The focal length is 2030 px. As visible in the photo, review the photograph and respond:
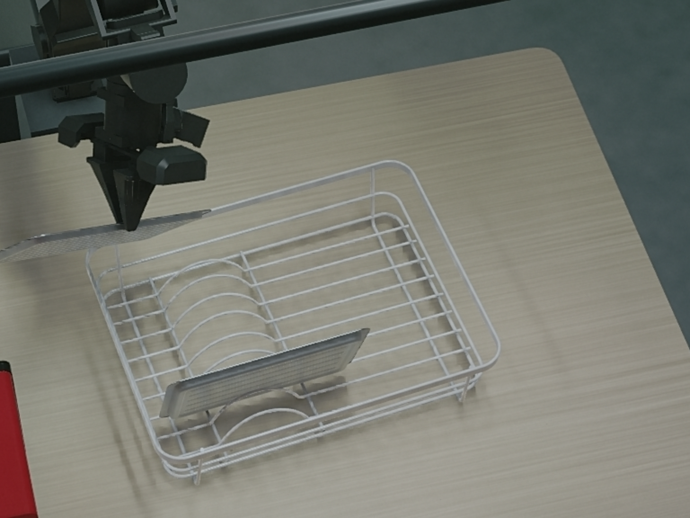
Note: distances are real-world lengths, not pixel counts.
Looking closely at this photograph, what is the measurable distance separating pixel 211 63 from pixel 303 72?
0.161m

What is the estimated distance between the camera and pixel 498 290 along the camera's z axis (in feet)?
7.792

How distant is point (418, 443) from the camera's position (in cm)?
224.9

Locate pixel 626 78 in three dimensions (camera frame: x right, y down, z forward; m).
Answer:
(0.495, -0.316, 3.563)

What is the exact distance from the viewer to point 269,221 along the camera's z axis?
95.31 inches

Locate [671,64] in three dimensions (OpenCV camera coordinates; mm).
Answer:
(577, -344, 3587)

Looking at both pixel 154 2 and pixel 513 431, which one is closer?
pixel 154 2

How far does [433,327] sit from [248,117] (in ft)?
1.247

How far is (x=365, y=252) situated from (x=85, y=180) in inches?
13.82

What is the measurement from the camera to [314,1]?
364.1cm

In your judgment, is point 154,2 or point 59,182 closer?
point 154,2

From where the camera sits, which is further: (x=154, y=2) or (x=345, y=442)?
(x=345, y=442)

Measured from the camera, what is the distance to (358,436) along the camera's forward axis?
225.1cm

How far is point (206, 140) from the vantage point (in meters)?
2.490

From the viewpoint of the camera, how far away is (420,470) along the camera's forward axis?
7.311ft

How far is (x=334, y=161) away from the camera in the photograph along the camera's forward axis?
2479 millimetres

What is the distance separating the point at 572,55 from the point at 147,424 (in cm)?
167.1

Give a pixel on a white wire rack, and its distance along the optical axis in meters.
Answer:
(280, 192), 2.321 meters

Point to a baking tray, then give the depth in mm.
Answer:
[192,393], 2128 mm
